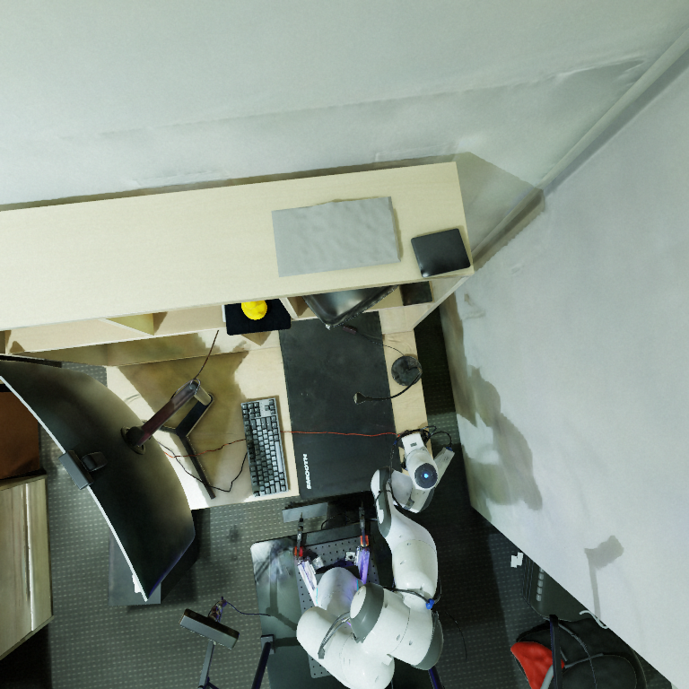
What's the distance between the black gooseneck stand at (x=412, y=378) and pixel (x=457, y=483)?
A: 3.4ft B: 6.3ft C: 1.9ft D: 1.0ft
A
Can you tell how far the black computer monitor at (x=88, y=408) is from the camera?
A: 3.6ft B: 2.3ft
A
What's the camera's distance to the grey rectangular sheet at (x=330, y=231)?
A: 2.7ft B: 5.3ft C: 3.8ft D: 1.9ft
A
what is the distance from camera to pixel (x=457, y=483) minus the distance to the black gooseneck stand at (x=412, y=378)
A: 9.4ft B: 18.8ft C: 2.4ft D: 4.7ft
C
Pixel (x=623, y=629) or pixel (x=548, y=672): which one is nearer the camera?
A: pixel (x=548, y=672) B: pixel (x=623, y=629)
B
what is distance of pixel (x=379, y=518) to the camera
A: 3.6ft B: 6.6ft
A
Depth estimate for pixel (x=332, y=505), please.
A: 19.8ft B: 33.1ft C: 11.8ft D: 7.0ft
D
